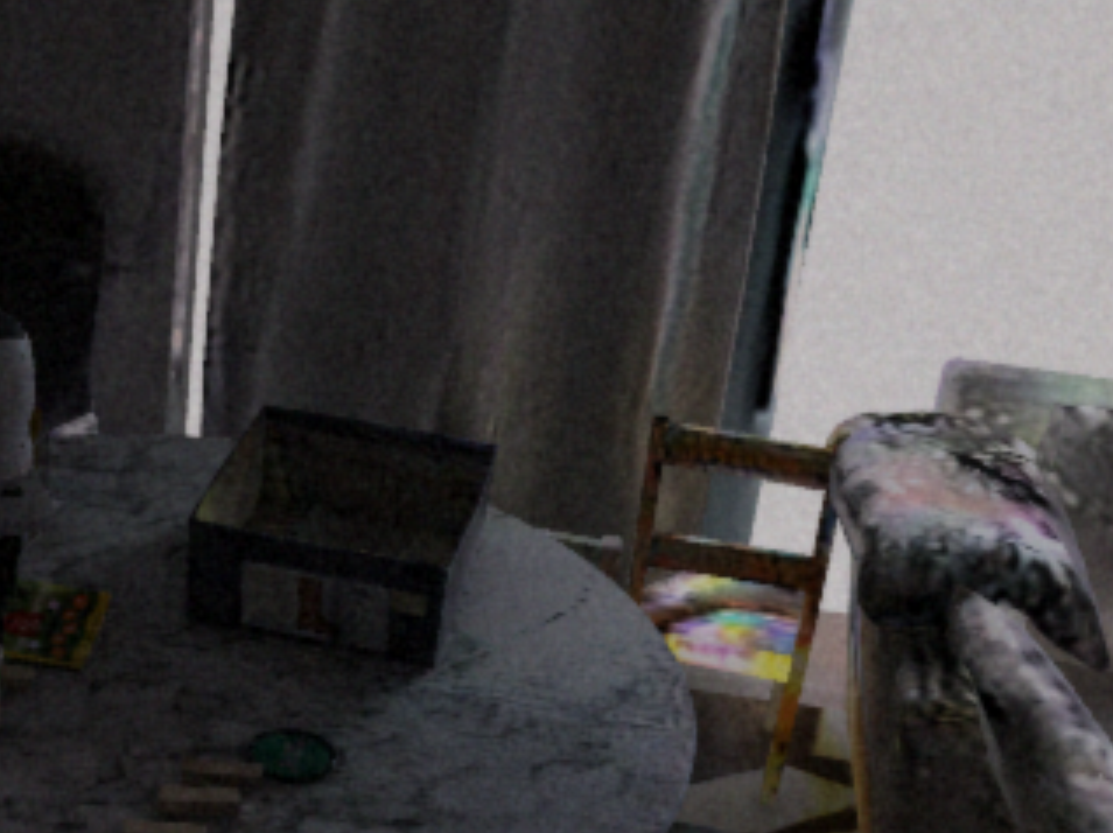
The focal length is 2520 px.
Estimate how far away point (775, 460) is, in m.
3.492
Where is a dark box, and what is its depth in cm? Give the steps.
Pixel: (372, 565)
Edge pixels: (196, 506), (475, 558)
Span in the image = √((475 - 196)² + (558 - 506)²) = 284 px
Actual span ≈ 29.9 cm
Depth = focal length · actual span / span in the image = 2520 · 29.9 / 284 = 265.3 cm
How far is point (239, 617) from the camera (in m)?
2.601
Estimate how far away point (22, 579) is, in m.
2.667
